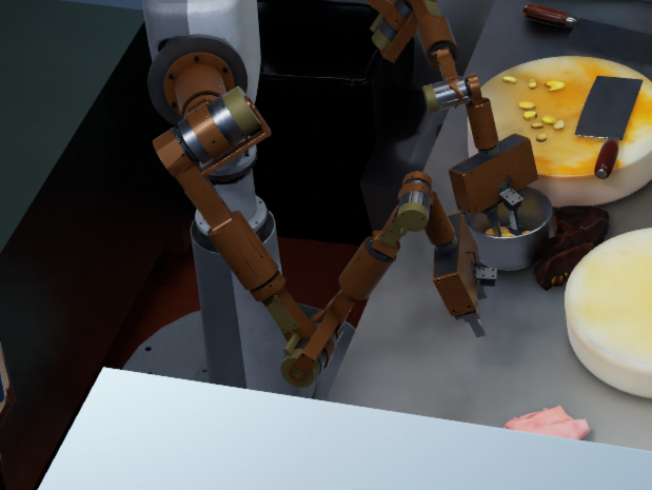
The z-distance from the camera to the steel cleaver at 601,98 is 14.1 feet.
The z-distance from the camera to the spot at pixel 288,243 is 17.8 feet.
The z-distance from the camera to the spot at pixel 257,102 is 16.9 feet.
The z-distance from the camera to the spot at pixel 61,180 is 14.7 feet.
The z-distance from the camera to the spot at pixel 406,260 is 13.4 feet.
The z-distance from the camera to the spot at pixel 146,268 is 16.4 feet.
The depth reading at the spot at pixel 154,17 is 12.5 feet.
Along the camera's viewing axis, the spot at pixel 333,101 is 16.7 feet out.
